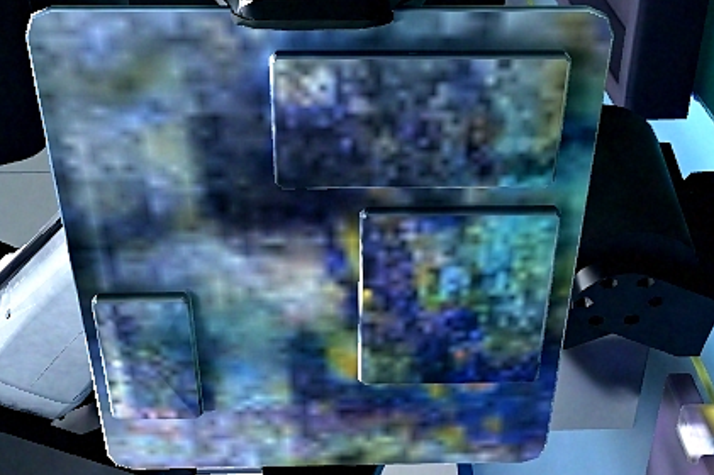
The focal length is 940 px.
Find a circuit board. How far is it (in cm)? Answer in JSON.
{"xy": [319, 204], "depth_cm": 10.3}
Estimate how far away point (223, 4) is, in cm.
9.4
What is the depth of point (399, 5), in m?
0.09
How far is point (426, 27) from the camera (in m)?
0.09
